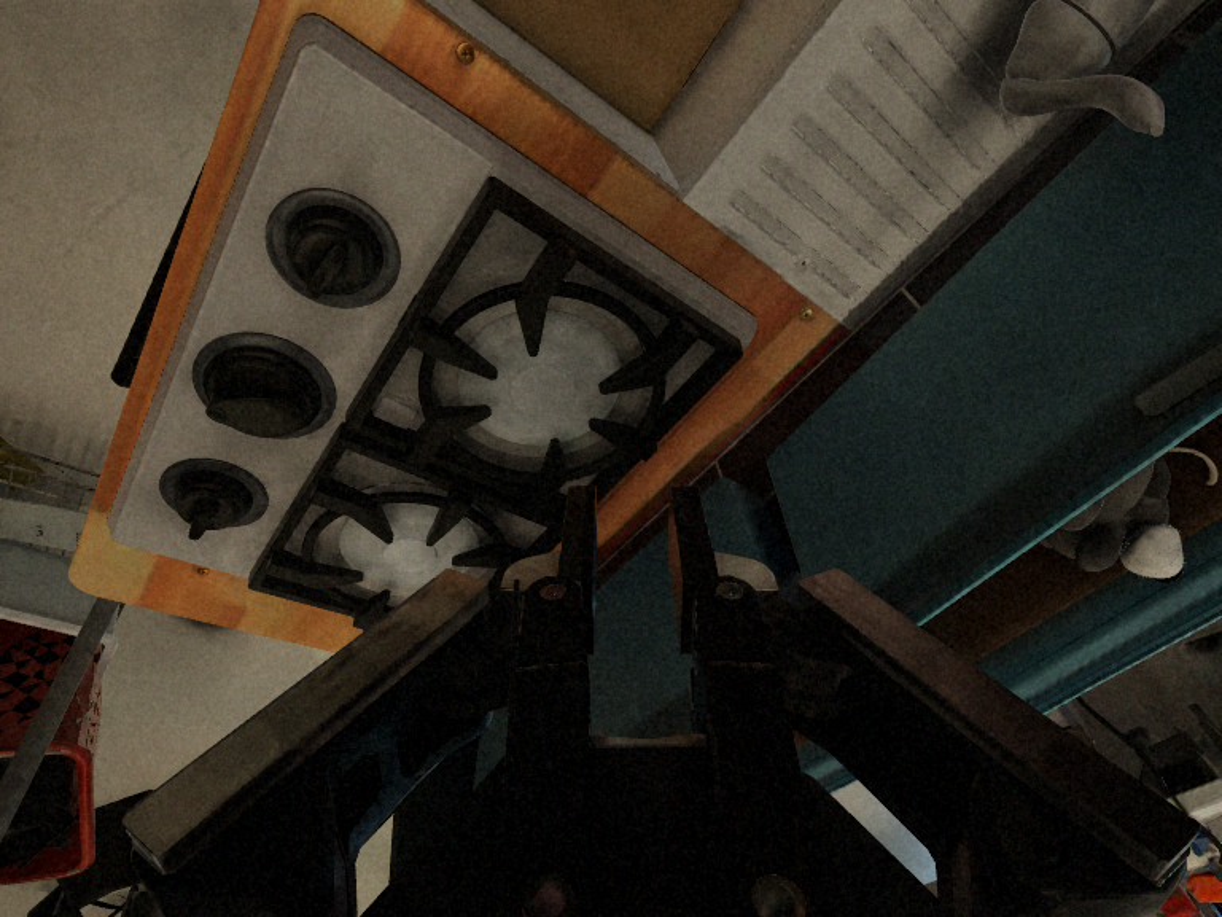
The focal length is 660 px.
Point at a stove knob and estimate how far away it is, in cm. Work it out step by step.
Pixel: (325, 236)
Opposite edges: (292, 269), (372, 229)
Size in pixels = √((372 - 292)² + (269 - 229)²) = 89 px
Physical size ≈ 3.4 cm
Depth = focal length × physical size / size in pixels = 660 × 3.4 / 89 = 25.2 cm
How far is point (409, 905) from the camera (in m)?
0.079
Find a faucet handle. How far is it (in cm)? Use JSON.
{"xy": [1074, 43], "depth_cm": 20.5}
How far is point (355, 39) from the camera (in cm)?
22.8
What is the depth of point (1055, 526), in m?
0.178
